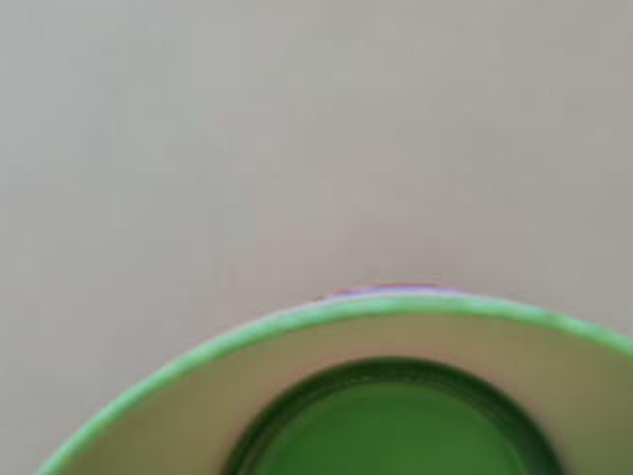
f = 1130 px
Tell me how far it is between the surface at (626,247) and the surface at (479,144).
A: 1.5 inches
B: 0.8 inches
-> A: 1.5 inches
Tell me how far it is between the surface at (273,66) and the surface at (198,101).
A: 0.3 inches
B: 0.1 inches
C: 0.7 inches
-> C: 0.7 inches
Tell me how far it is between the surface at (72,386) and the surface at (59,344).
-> 0.4 inches
